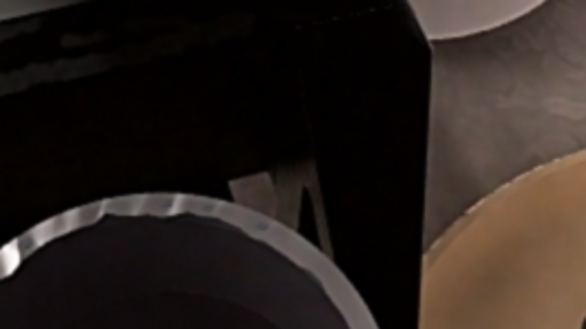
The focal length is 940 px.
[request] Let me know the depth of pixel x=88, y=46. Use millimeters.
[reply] Approximately 127 mm.
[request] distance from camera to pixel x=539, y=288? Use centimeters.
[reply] Approximately 25.7 cm.
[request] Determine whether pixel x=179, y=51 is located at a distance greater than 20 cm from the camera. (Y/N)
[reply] N.
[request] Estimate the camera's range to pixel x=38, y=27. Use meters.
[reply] Approximately 0.128 m.
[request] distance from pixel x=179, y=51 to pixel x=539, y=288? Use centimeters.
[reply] Approximately 16.1 cm.
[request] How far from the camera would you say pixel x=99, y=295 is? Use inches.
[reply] Approximately 3.9 in.
